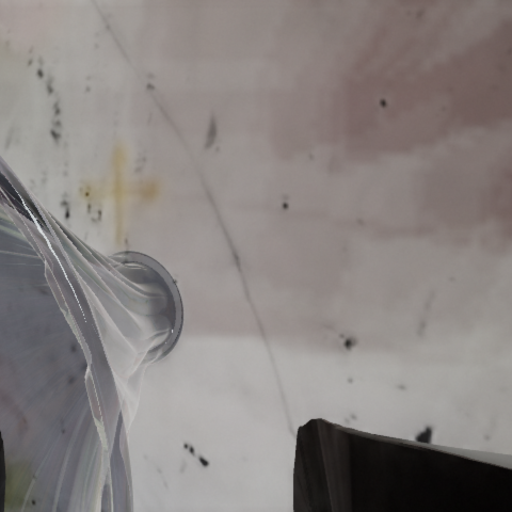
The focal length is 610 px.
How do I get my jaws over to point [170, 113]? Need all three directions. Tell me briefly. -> Move 1 millimetre to the right, 57 millimetres up and 75 millimetres forward.
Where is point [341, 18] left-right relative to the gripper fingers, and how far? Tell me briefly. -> It comes to 38 millimetres to the right.
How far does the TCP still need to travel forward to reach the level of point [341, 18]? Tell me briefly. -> 54 millimetres forward.
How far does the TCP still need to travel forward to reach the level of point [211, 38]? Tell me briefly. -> 69 millimetres.
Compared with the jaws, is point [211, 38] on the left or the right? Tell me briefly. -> Pretty sure it's right.
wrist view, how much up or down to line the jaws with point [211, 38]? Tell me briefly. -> 74 millimetres up relative to the gripper axis.
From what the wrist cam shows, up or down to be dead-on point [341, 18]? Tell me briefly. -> Up, as the camera sees it.
